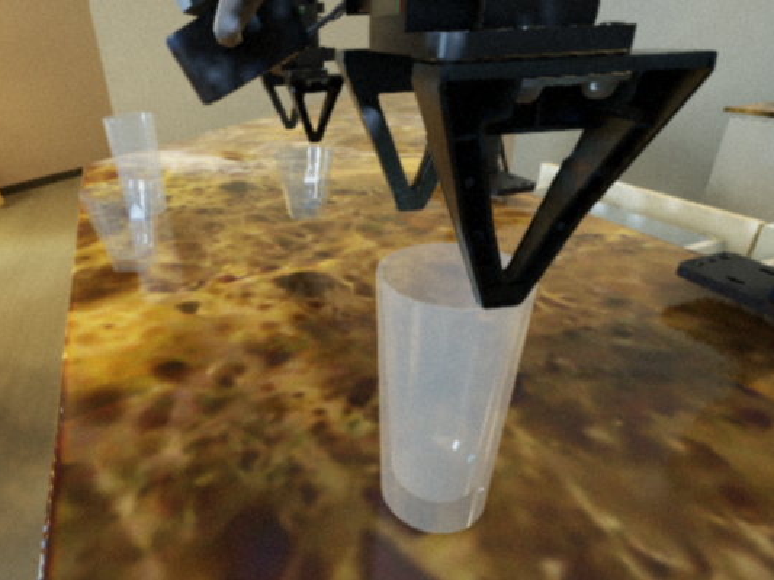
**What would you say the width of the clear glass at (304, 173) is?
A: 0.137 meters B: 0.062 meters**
B: 0.062 meters

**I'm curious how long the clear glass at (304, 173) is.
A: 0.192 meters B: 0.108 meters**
B: 0.108 meters

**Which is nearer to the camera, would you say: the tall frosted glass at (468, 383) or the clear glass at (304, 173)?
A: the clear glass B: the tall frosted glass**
B: the tall frosted glass

